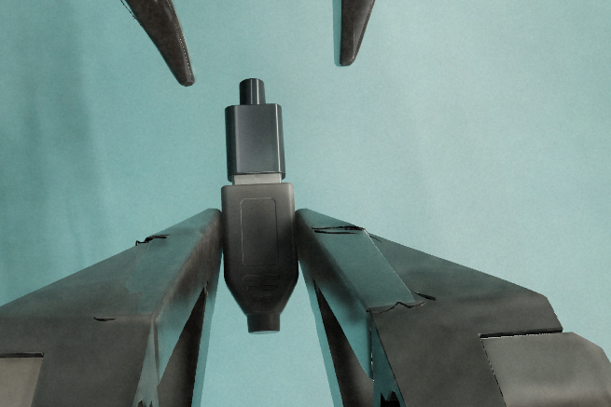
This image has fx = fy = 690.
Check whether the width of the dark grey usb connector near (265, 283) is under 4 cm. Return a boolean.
true
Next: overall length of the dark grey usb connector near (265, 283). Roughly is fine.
4 cm
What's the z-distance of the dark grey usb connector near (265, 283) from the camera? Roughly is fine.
16 cm
